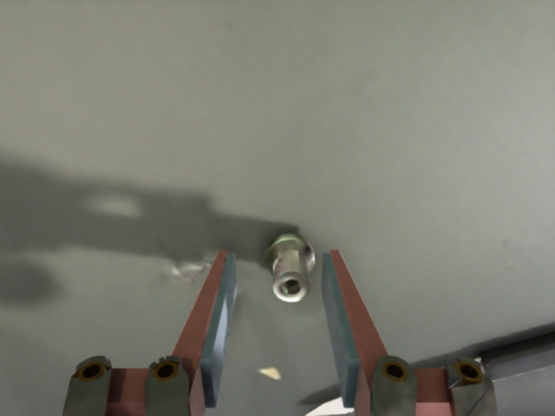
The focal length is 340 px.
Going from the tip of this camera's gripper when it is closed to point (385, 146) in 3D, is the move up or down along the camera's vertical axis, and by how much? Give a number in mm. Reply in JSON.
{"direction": "up", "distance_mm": 55}

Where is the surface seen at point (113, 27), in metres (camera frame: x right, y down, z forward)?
(-0.064, -0.070, 0.132)

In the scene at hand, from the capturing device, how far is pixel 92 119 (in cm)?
14.6

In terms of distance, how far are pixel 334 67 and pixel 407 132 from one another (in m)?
0.042

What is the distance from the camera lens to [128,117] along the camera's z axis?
0.477 ft

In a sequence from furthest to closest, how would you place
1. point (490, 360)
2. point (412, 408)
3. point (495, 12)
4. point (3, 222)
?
1. point (490, 360)
2. point (3, 222)
3. point (495, 12)
4. point (412, 408)

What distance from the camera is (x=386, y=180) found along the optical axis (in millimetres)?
156

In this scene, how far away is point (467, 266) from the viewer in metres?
0.173

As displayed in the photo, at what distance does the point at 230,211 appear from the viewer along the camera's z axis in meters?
0.162

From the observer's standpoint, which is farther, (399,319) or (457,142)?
(399,319)

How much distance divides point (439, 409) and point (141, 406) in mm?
72

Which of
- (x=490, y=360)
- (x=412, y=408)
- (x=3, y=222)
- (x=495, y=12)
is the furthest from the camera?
(x=490, y=360)

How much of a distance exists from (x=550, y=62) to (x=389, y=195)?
0.264 feet

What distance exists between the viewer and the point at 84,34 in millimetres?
133

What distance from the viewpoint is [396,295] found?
18.0 cm

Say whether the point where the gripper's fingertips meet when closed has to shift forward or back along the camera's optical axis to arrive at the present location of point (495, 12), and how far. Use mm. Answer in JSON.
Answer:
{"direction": "back", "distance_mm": 23}

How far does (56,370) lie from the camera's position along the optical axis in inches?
8.01

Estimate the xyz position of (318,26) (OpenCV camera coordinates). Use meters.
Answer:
(0.016, -0.070, 0.131)

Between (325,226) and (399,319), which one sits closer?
(325,226)

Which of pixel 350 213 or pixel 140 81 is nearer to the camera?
pixel 140 81

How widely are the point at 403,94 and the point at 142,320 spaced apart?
0.174 meters

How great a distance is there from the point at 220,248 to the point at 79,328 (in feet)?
0.321

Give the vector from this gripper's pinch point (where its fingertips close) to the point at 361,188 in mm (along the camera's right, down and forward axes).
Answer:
(38, -37, 5)

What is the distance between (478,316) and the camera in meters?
0.185

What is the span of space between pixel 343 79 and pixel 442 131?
4.9 centimetres

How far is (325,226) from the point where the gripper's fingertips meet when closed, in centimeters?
3.2

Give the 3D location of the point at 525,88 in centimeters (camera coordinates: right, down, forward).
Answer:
(10.2, -4.9, 14.0)
